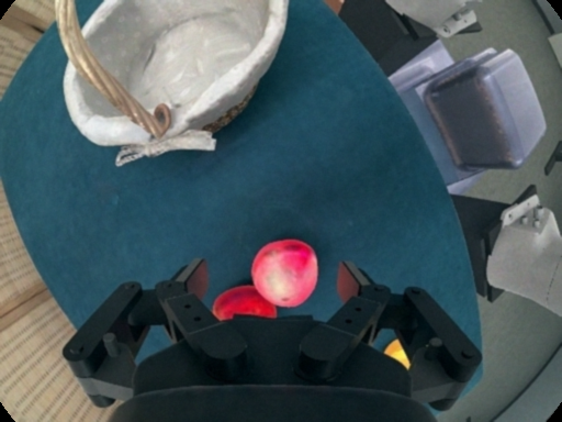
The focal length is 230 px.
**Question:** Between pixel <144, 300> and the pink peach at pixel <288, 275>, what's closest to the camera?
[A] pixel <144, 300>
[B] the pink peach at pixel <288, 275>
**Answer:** [A]

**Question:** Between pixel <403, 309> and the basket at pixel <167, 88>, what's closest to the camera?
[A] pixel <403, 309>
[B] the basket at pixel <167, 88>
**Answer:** [A]

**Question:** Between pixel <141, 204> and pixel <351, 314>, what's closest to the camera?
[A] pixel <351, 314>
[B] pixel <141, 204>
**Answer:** [A]

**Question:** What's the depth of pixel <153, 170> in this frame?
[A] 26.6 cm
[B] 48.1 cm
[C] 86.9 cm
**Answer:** [A]

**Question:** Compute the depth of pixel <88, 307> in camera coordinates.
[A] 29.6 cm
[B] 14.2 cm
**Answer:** [A]

